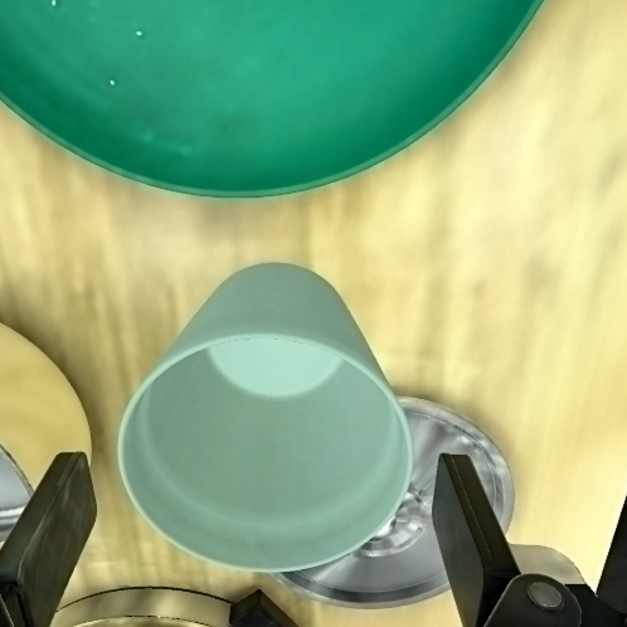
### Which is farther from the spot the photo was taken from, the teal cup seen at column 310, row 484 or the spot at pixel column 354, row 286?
the spot at pixel column 354, row 286

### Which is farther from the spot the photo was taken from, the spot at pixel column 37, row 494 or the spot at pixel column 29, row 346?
the spot at pixel column 29, row 346

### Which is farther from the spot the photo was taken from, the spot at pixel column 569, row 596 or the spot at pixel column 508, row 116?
the spot at pixel column 508, row 116

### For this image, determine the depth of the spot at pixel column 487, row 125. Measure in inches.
approximately 7.4 inches

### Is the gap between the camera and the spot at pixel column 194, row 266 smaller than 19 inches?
yes

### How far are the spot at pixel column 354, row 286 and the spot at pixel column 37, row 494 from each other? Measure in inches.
approximately 5.0 inches

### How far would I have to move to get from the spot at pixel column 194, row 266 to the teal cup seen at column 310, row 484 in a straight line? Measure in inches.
approximately 3.4 inches

